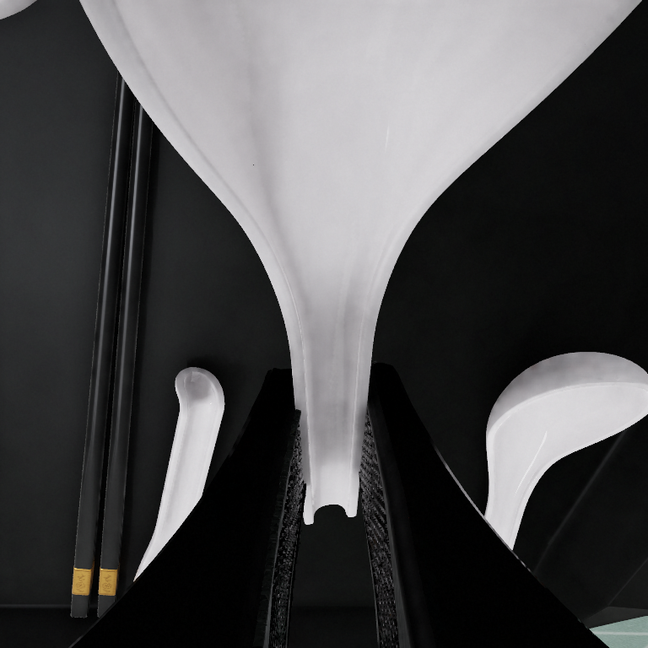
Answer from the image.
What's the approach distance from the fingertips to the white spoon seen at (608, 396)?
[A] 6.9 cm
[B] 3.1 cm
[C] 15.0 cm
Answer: [B]
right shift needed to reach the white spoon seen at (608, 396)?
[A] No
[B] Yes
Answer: [B]
